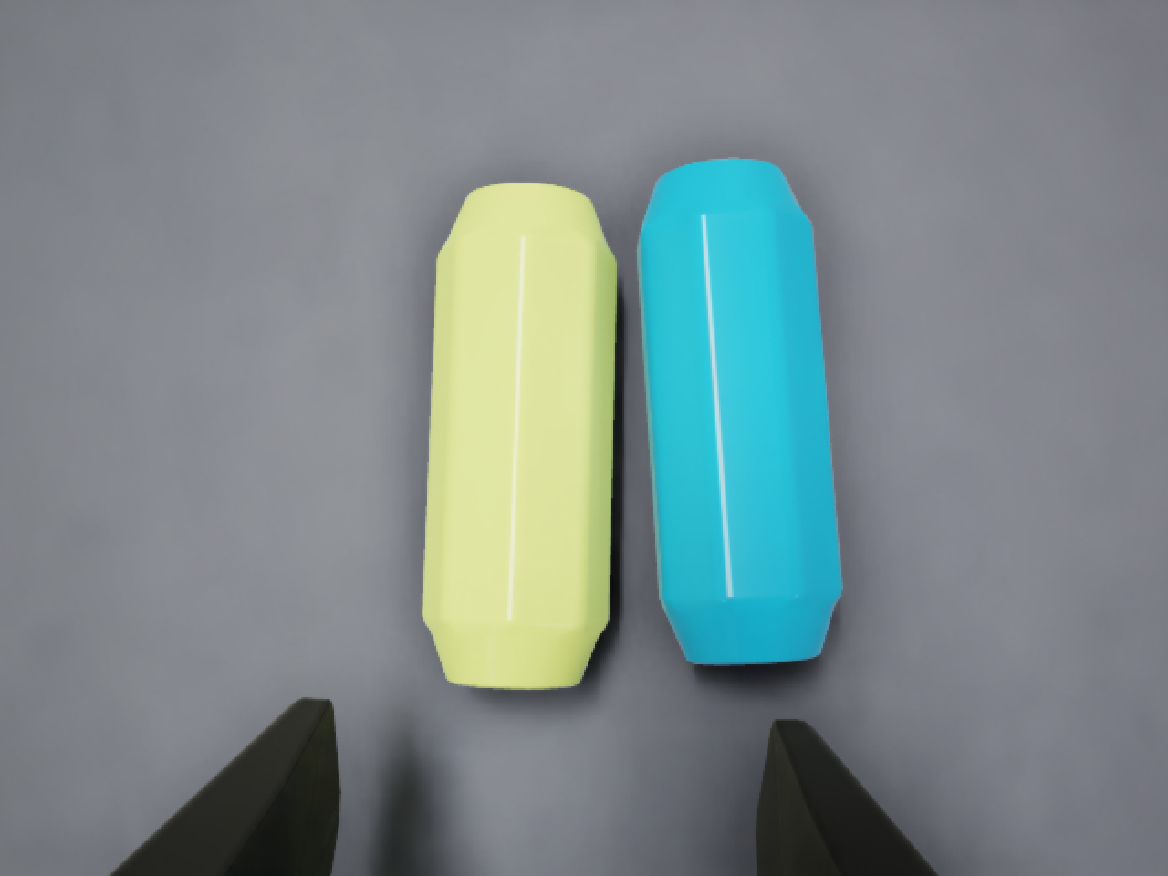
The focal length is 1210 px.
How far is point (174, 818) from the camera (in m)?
0.083
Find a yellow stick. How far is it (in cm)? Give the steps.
Location: (493, 312)
Edges: (513, 689), (526, 182)
Apparent size = √((526 − 513)² + (689 − 182)²) = 507 px
Real size ≈ 5.1 cm
Depth = focal length × real size ÷ apparent size = 1210 × 5.1 ÷ 507 = 12.2 cm
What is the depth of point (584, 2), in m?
0.144
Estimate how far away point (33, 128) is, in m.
0.141
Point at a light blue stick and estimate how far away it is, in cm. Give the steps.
Location: (707, 254)
Edges: (715, 159), (756, 663)
Apparent size = √((756 − 715)² + (663 − 159)²) = 506 px
Real size ≈ 5.1 cm
Depth = focal length × real size ÷ apparent size = 1210 × 5.1 ÷ 506 = 12.2 cm
